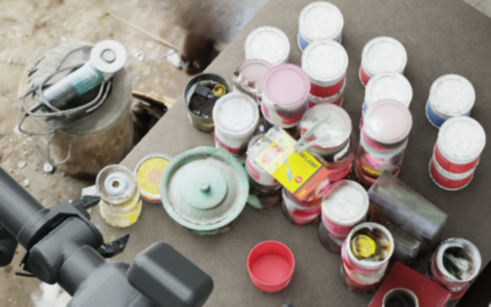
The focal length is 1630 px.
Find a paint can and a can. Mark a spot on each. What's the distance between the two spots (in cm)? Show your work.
Paint can: pixel (449, 153), depth ~ 378.4 cm
Can: pixel (242, 123), depth ~ 380.1 cm
Gap across the image ~ 48.6 cm
Depth gap = 380.1 - 378.4 = 1.7 cm
Distance = sqrt(gap across the image**2 + depth gap**2) = sqrt(48.6**2 + 1.7**2) = 48.6 cm
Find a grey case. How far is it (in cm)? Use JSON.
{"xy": [430, 221], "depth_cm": 374.7}
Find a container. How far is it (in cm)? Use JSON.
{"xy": [354, 277], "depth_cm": 378.0}
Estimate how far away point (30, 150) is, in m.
4.749
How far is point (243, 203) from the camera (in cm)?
386.1
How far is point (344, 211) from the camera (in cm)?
371.1
